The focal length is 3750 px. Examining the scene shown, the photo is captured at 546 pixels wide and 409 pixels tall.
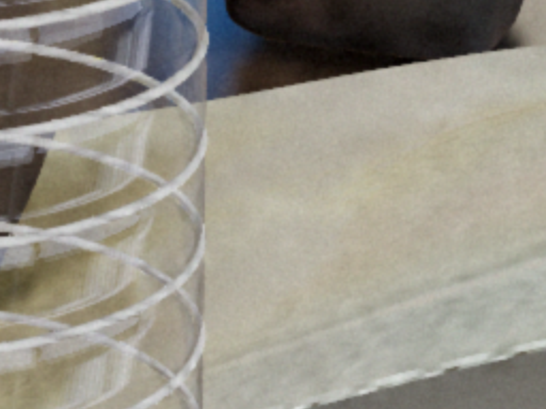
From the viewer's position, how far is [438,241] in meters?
0.418

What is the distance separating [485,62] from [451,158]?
0.194ft

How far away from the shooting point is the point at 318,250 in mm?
430

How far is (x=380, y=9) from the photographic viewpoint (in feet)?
1.790

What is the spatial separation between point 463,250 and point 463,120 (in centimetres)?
5.1

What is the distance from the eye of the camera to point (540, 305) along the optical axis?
397 mm

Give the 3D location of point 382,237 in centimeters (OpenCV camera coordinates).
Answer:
(1.2, 0.4, 42.5)

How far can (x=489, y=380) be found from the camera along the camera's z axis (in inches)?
17.15

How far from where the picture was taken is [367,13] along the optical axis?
54.6cm

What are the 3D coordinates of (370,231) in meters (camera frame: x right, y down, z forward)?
(0.011, 0.003, 0.429)

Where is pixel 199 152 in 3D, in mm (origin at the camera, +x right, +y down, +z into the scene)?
(-7, -5, 358)

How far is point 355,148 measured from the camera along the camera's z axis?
46.4cm

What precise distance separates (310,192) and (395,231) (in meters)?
0.026

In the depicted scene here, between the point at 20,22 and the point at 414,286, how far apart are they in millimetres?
92

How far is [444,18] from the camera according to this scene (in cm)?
54.4

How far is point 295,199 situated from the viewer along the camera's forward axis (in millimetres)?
448
